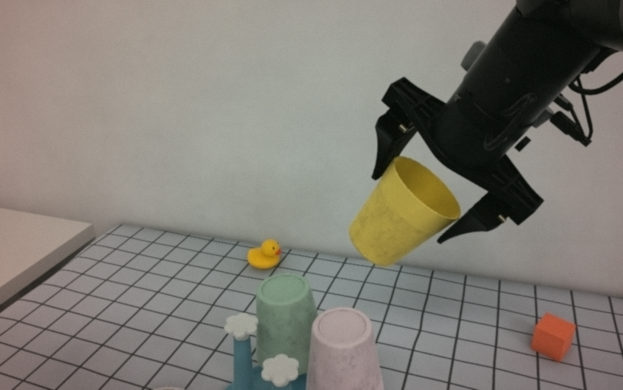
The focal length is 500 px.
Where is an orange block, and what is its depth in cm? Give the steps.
Location: (552, 330)
Edge pixels: (544, 355), (560, 318)
Size in pixels = √((560 − 544)² + (355 − 318)²) = 40 px
Physical size ≈ 4.8 cm
Distance from the camera = focal length × physical size / size in pixels = 500 × 4.8 / 40 = 60.0 cm
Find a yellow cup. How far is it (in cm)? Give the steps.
Location: (384, 237)
Edge pixels: (360, 254), (437, 176)
Size in pixels = √((437 − 360)² + (254 − 176)²) = 110 px
Physical size ≈ 10.4 cm
Distance from the camera = focal length × physical size / size in pixels = 500 × 10.4 / 110 = 47.3 cm
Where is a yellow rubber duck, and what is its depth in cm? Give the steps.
Location: (257, 256)
Edge pixels: (250, 264), (279, 248)
Size in pixels = √((279 − 250)² + (264 − 248)²) = 33 px
Physical size ≈ 5.2 cm
Distance from the camera = focal length × physical size / size in pixels = 500 × 5.2 / 33 = 78.8 cm
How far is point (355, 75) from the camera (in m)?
0.681
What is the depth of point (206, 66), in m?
0.743
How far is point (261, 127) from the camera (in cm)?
75.8
